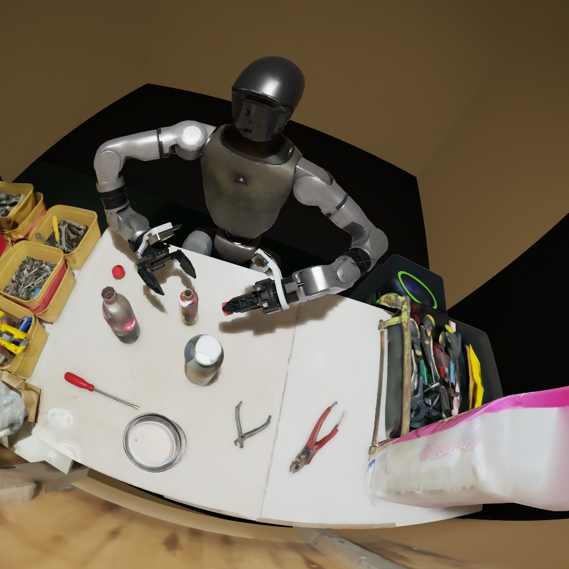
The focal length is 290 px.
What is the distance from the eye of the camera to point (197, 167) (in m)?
2.03

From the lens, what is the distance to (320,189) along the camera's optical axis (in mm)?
549

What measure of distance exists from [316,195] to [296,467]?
590mm

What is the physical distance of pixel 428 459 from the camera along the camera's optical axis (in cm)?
42.2

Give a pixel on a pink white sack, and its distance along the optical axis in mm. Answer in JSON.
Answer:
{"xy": [498, 470], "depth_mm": 270}

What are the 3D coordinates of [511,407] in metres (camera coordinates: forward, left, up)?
(0.305, -0.338, -0.183)

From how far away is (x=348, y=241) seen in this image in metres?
2.04

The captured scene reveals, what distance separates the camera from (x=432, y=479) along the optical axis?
15.40 inches

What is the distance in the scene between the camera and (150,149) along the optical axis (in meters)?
0.50

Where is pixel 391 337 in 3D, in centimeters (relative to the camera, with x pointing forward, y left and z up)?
(78.5, -31.1, -15.4)

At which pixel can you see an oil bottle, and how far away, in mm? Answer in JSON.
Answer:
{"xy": [190, 302], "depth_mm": 584}

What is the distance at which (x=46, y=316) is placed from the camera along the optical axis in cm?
51.9

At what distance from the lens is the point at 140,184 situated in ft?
5.91

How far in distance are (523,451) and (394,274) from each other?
2.411 feet

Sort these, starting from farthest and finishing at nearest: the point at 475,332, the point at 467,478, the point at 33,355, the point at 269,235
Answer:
1. the point at 269,235
2. the point at 475,332
3. the point at 33,355
4. the point at 467,478

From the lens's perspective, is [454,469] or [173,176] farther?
[173,176]

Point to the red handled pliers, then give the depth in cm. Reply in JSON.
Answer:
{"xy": [303, 459], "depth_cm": 56.7}

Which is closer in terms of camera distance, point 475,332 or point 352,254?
point 352,254

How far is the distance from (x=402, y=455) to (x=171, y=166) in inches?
88.40

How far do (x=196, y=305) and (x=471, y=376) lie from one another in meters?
0.82
